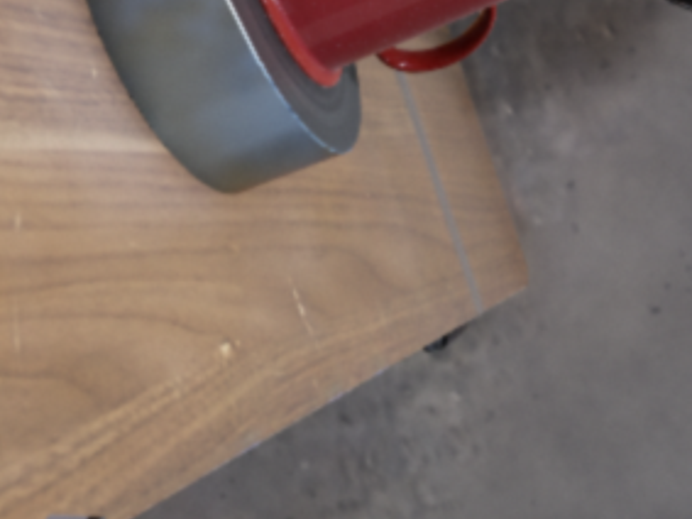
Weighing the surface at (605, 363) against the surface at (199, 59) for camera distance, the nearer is the surface at (199, 59).
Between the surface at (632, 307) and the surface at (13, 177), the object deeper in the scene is the surface at (632, 307).
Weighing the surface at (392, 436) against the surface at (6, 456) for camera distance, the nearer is the surface at (6, 456).
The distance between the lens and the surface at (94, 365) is 13.7 inches.
